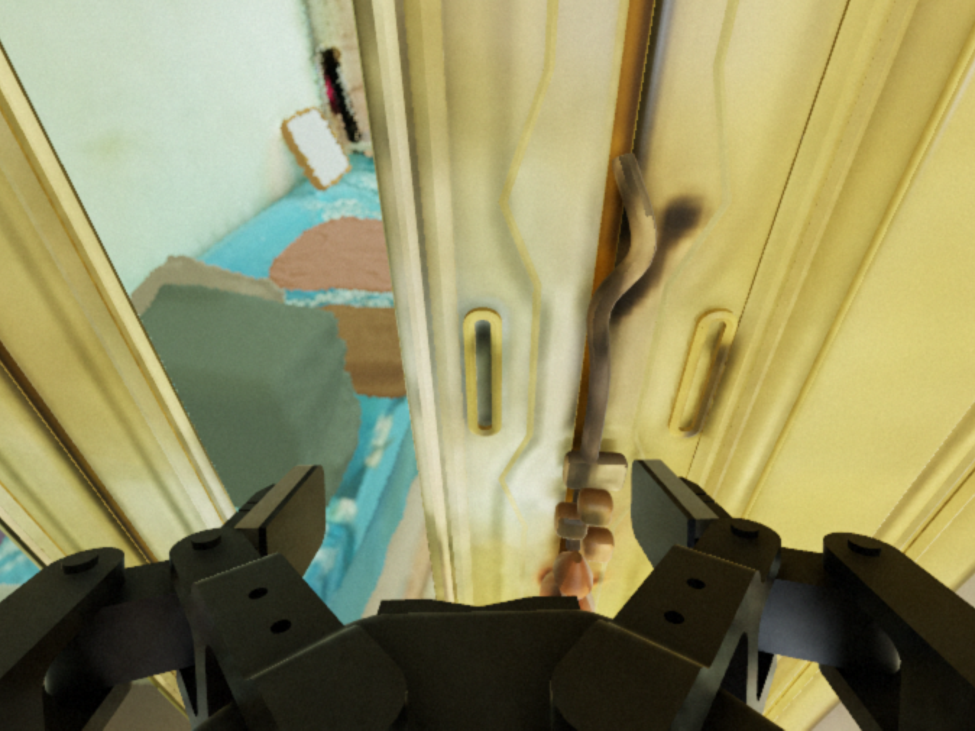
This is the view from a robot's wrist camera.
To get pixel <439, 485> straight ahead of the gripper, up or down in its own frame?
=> down
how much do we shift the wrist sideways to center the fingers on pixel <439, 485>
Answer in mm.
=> 25 mm left
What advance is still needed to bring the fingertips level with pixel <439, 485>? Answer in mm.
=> 160 mm
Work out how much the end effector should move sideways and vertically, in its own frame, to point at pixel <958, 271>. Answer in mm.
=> 206 mm right / 63 mm up
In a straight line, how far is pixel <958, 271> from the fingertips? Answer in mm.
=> 226 mm
